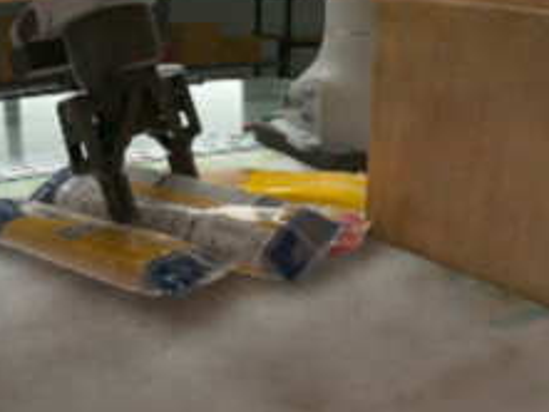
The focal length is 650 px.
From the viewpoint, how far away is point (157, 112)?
530 mm

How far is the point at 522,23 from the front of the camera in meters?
0.40

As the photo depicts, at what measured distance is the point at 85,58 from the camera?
47.8 cm

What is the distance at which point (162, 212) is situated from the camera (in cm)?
50.2

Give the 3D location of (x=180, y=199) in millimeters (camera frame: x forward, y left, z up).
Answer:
(512, 75, 5)

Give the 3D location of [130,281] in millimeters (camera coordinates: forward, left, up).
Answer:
(423, 96, -49)

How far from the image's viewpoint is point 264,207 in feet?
1.62

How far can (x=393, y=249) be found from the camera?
20.55 inches

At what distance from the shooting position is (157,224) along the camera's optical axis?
496 millimetres

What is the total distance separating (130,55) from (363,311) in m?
0.26

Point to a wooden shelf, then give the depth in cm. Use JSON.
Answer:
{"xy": [463, 162], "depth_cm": 45.7}

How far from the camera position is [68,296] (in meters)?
0.43

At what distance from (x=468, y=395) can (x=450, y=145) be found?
205 millimetres
